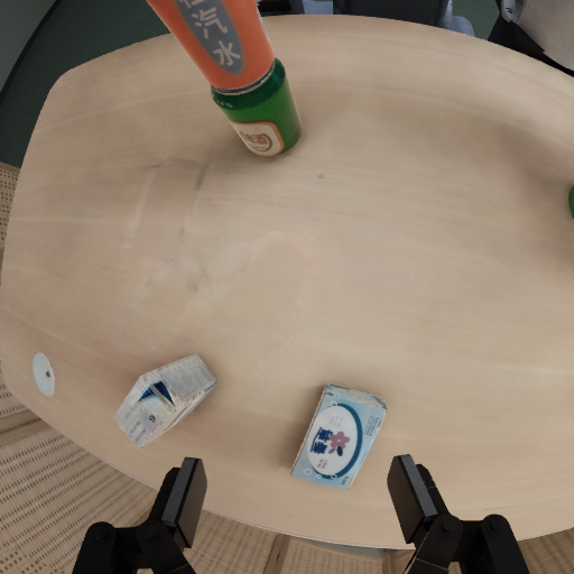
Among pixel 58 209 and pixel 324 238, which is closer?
pixel 324 238

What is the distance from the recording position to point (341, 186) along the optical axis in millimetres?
286

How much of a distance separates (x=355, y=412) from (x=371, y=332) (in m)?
0.078

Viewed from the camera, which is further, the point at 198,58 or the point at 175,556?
the point at 198,58

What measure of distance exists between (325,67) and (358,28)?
0.302ft

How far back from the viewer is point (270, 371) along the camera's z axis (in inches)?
11.71

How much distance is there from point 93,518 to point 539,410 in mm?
1125

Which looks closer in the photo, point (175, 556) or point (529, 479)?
point (175, 556)

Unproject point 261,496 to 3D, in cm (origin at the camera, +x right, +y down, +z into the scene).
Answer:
(-3.1, 25.4, 29.8)

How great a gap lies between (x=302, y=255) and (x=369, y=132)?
0.501 feet

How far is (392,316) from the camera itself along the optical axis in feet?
0.902

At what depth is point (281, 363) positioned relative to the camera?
295 mm

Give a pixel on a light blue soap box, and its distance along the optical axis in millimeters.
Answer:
[342,407], 249 millimeters

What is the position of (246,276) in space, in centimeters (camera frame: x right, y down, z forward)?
(-4.2, -1.1, 30.4)

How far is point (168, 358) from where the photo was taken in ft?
1.053

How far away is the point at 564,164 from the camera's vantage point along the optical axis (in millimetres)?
230

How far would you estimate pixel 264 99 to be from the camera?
197 millimetres

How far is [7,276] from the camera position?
0.404 meters
